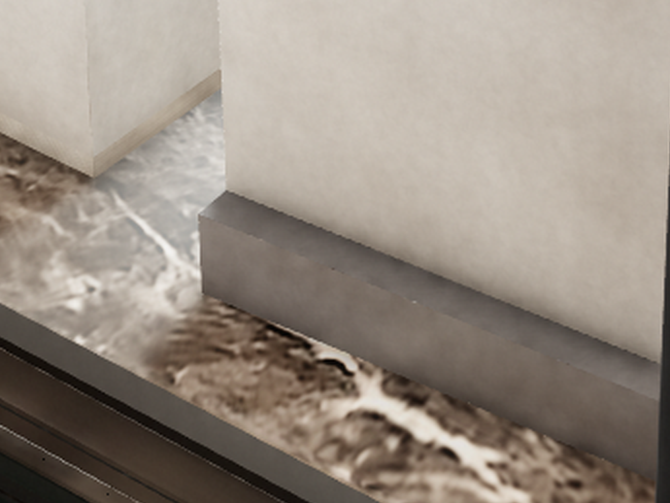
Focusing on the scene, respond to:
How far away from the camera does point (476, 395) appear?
1.626 metres

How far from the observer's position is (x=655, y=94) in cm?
153.1

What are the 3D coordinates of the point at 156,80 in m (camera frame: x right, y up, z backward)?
(-0.062, 0.059, -1.740)

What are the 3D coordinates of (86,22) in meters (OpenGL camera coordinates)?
(-0.084, 0.078, -1.693)

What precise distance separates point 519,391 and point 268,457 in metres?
0.084

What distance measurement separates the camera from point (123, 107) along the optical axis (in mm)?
1730

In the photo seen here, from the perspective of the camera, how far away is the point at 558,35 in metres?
1.542

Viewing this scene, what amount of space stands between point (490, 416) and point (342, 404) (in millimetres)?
49

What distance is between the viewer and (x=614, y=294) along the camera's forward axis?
1.588 meters

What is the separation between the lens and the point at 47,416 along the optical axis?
1.662 m

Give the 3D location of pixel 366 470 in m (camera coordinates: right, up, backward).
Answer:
(0.010, -0.070, -1.607)

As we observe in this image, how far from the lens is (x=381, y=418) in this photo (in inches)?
64.07

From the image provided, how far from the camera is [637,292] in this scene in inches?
62.24

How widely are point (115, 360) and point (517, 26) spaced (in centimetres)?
19.7

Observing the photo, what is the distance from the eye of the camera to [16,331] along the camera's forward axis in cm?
168.3
